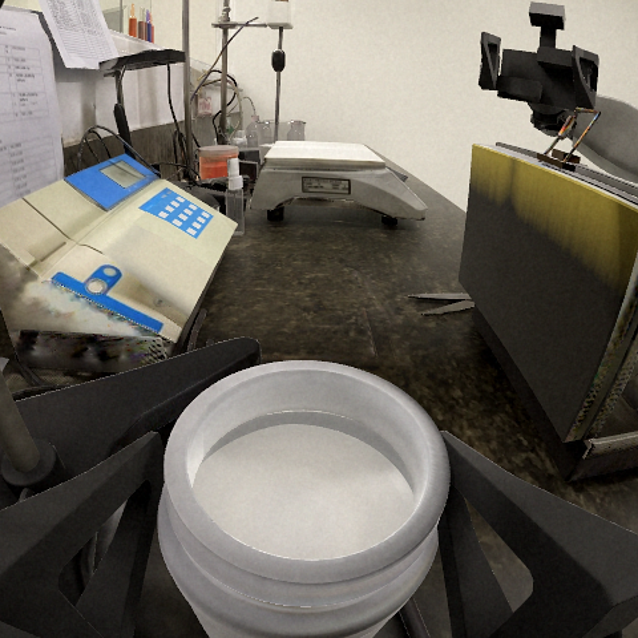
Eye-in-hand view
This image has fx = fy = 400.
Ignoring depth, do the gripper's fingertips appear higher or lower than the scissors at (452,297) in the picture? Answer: lower
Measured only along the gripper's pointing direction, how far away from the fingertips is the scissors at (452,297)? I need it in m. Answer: 0.288
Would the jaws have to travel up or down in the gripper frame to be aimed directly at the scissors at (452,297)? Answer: down
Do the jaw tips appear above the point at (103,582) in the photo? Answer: yes
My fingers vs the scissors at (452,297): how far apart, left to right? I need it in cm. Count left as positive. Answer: -15.9
